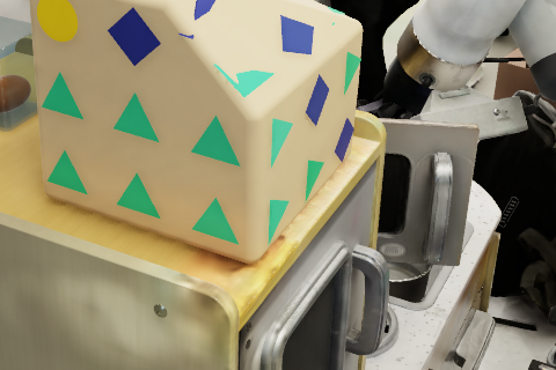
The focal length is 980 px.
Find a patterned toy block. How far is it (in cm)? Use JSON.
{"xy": [217, 146], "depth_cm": 62.5}
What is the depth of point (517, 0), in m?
0.948
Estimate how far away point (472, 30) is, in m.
0.973
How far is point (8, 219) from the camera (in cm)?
67.1
